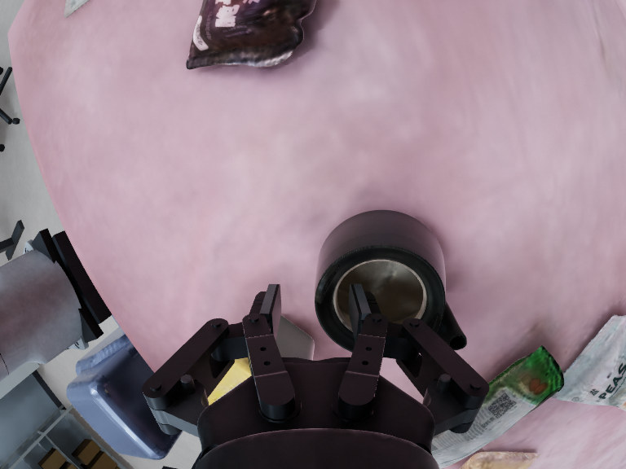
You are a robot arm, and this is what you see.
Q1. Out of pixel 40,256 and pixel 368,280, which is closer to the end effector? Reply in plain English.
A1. It's pixel 368,280.

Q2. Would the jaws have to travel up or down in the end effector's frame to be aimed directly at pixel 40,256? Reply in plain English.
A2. Go down.

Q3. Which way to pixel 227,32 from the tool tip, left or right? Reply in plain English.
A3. Left.

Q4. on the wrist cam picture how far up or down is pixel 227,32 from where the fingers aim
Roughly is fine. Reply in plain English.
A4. About 7 inches up.

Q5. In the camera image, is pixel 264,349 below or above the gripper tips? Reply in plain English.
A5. Pixel 264,349 appears below the gripper tips in the camera image.

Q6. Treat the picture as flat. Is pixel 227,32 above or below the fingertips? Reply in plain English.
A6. Pixel 227,32 appears above the fingertips in the picture.

